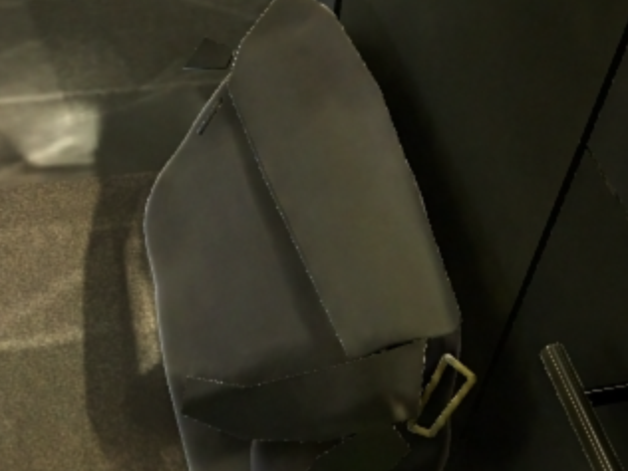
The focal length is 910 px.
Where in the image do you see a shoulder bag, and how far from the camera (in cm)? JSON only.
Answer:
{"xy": [265, 360], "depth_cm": 65.2}

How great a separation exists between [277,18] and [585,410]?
1.515 feet

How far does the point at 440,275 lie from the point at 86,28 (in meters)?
0.749

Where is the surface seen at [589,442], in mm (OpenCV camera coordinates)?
(124, 93, 406)

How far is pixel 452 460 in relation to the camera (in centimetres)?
77.6

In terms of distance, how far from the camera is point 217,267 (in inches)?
28.98

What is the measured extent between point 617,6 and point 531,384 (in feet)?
0.777

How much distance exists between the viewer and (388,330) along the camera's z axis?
1.795 ft

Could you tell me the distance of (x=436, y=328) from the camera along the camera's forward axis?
0.529 m

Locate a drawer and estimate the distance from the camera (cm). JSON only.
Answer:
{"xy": [617, 380], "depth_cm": 45.1}

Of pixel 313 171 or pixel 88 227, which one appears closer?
pixel 313 171

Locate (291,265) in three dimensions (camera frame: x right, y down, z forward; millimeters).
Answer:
(-17, 22, 657)

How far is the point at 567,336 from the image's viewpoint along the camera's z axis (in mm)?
497

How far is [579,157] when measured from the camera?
0.465 metres

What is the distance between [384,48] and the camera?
0.742 meters

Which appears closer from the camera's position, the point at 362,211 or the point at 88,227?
the point at 362,211

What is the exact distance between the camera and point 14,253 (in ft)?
2.911

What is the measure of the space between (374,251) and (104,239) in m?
0.410

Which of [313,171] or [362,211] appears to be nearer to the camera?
[362,211]
